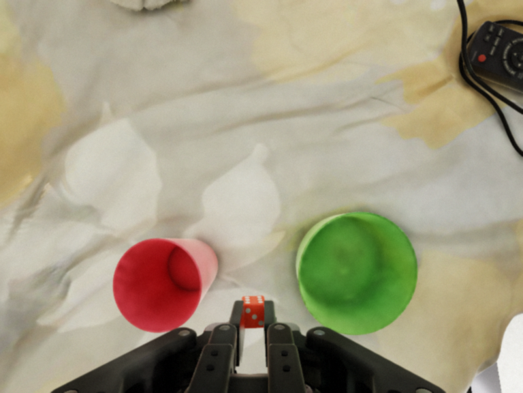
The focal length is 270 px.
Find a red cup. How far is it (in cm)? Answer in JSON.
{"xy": [160, 281], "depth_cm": 28.0}
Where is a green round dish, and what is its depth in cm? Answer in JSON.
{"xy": [339, 274], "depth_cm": 30.5}
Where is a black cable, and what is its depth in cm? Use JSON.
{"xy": [461, 5], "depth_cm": 22.1}
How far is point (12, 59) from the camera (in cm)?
31.4
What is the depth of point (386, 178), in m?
0.292
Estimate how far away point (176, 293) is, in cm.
28.3
